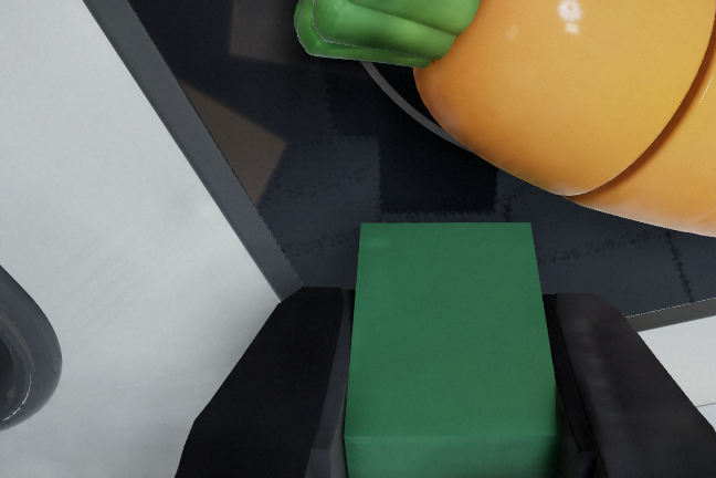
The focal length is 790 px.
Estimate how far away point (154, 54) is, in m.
0.127
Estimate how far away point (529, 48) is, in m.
0.087
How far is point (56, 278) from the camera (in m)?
0.166
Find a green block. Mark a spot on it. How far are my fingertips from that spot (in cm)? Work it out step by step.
Where the fingertips would meet: pixel (446, 348), depth ≈ 12.3 cm
Green block: pixel (434, 360), depth ≈ 10.1 cm
Forward = object depth − fingertip depth = 10.1 − 12.3 = -2.2 cm
Right of the fingertips ≈ -0.2 cm
Down from the fingertips ≈ -0.1 cm
Total distance = √(forward² + right² + down²) = √((-2.2)² + (-0.2)² + (-0.1)²) = 2.2 cm
